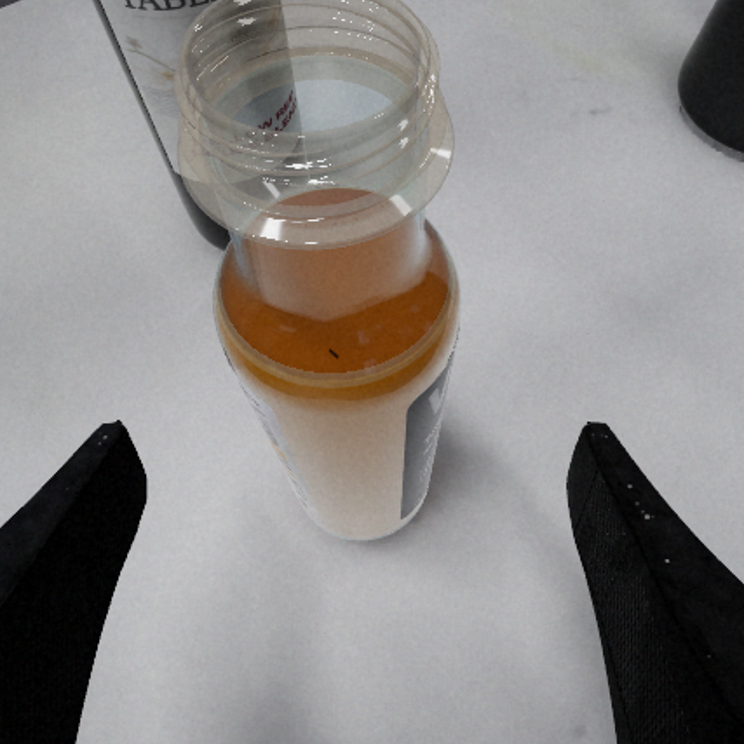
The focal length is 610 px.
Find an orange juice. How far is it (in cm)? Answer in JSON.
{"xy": [363, 131], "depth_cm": 7.4}
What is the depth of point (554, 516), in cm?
24.0
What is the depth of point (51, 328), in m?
0.278
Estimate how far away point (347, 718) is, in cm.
20.8
